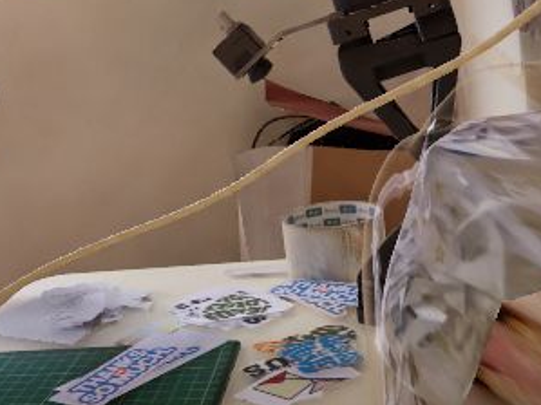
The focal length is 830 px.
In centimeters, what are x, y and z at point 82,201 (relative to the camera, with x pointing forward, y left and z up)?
(112.2, 25.9, 0.1)

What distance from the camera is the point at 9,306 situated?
685mm

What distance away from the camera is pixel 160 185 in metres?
1.10

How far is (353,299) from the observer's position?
23.85 inches

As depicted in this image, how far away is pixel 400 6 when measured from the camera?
0.44 metres

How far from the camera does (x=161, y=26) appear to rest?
1.05 m

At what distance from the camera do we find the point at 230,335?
22.71 inches

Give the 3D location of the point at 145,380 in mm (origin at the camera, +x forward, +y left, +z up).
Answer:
(510, 77, -109)

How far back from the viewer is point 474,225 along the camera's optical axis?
37.2cm

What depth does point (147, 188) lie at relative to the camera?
1.11 meters

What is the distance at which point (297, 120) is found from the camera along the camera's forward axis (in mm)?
1058

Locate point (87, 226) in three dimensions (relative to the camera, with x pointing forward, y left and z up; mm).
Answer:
(1130, 253, -34)
